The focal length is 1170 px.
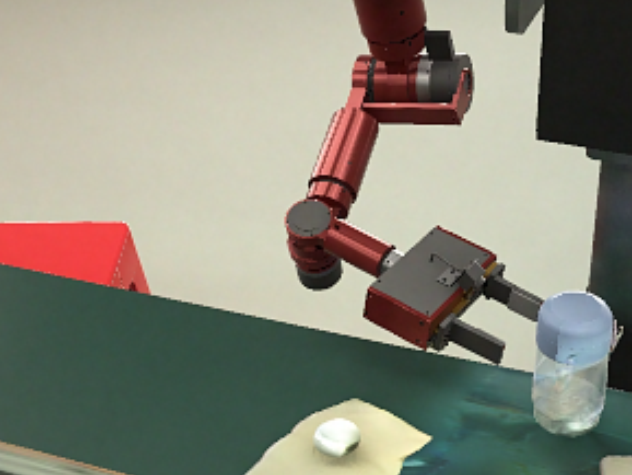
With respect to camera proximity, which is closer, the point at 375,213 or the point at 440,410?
the point at 440,410

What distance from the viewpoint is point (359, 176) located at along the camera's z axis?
4.811 feet

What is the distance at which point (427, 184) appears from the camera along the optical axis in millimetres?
3153

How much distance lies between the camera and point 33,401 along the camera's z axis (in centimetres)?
136.4

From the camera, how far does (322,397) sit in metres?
1.342

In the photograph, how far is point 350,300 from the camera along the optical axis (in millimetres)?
2734

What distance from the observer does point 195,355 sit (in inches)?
55.82

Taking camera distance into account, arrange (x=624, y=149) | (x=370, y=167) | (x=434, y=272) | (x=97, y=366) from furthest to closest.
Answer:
(x=370, y=167), (x=97, y=366), (x=434, y=272), (x=624, y=149)

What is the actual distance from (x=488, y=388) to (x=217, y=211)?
6.006ft

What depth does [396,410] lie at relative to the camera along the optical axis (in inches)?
51.81

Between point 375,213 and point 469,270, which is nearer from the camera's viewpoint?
point 469,270

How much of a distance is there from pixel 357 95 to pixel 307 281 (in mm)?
257

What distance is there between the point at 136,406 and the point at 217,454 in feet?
0.424

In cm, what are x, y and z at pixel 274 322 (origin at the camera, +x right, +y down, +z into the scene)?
(-5.1, 10.6, 146.4)

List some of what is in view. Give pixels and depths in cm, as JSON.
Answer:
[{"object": "cream sheet", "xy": [289, 473], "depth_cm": 123.9}, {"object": "clear bottle", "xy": [584, 386], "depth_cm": 121.9}]

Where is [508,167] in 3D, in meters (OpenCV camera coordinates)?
(0.529, -0.192, 3.210)

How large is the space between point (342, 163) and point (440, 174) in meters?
1.772

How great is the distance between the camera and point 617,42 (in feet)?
3.812
